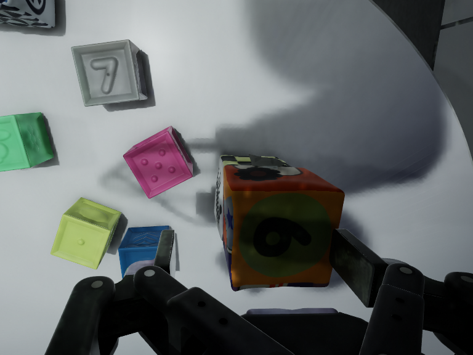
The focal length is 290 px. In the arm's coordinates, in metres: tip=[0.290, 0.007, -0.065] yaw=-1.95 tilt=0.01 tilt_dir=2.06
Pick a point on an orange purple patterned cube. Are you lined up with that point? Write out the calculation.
Orange purple patterned cube: at (261, 222)
Going straight down, the gripper lands at: (240, 213)
Offset right in the image: about 0.015 m
Offset up in the image: about -0.007 m
Image right, in the arm's axes = (cos(yaw), sin(yaw)) = (cos(-1.95), sin(-1.95)) = (-0.370, -0.929)
Image up, in the arm's axes = (-sin(yaw), cos(yaw)) = (0.929, -0.370)
Move = offset right * image right + offset up * image up = 0.015 * (-0.370, -0.929) + (-0.007) * (0.929, -0.370) = (-0.012, -0.011) m
Goal = tip + move = (0.290, 0.007) + (-0.012, -0.011) = (0.278, -0.004) m
Distance to move = sqrt((-0.012)^2 + (-0.011)^2) = 0.016 m
Lined up (within 0.02 m)? 0.016 < 0.02, so yes
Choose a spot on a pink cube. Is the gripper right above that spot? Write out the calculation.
Pink cube: at (156, 174)
Going straight down, the gripper lands at: (240, 213)
Offset right in the image: about -0.071 m
Offset up in the image: about -0.001 m
Image right, in the arm's axes = (cos(yaw), sin(yaw)) = (cos(-1.95), sin(-1.95)) = (-0.370, -0.929)
Image up, in the arm's axes = (-sin(yaw), cos(yaw)) = (0.929, -0.370)
Move = offset right * image right + offset up * image up = -0.071 * (-0.370, -0.929) + (-0.001) * (0.929, -0.370) = (0.025, 0.066) m
Goal = tip + move = (0.290, 0.007) + (0.025, 0.066) = (0.315, 0.073) m
Distance to move = sqrt(0.025^2 + 0.066^2) = 0.071 m
Lined up (within 0.02 m)? 0.071 >= 0.02, so no
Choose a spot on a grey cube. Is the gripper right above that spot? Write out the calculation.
Grey cube: at (116, 79)
Going straight down, the gripper lands at: (240, 213)
Offset right in the image: about -0.104 m
Offset up in the image: about 0.094 m
Image right, in the arm's axes = (cos(yaw), sin(yaw)) = (cos(-1.95), sin(-1.95)) = (-0.370, -0.929)
Image up, in the arm's axes = (-sin(yaw), cos(yaw)) = (0.929, -0.370)
Move = offset right * image right + offset up * image up = -0.104 * (-0.370, -0.929) + 0.094 * (0.929, -0.370) = (0.126, 0.062) m
Goal = tip + move = (0.290, 0.007) + (0.126, 0.062) = (0.416, 0.069) m
Distance to move = sqrt(0.126^2 + 0.062^2) = 0.140 m
Lined up (within 0.02 m)? 0.140 >= 0.02, so no
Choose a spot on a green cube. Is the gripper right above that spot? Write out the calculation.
Green cube: at (27, 135)
Going straight down, the gripper lands at: (240, 213)
Offset right in the image: about -0.204 m
Offset up in the image: about 0.039 m
Image right, in the arm's axes = (cos(yaw), sin(yaw)) = (cos(-1.95), sin(-1.95)) = (-0.370, -0.929)
Image up, in the arm's axes = (-sin(yaw), cos(yaw)) = (0.929, -0.370)
Move = offset right * image right + offset up * image up = -0.204 * (-0.370, -0.929) + 0.039 * (0.929, -0.370) = (0.112, 0.175) m
Goal = tip + move = (0.290, 0.007) + (0.112, 0.175) = (0.402, 0.182) m
Distance to move = sqrt(0.112^2 + 0.175^2) = 0.208 m
Lined up (within 0.02 m)? 0.208 >= 0.02, so no
